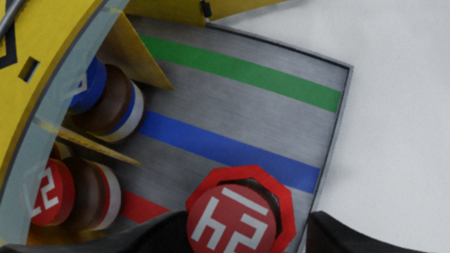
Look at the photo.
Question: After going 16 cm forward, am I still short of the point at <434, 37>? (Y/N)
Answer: N

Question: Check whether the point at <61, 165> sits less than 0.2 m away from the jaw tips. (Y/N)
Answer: Y

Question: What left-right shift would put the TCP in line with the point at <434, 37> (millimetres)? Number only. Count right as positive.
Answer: 159

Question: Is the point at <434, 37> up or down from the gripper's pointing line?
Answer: up

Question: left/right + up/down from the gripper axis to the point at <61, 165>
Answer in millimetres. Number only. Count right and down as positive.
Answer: -89, -27

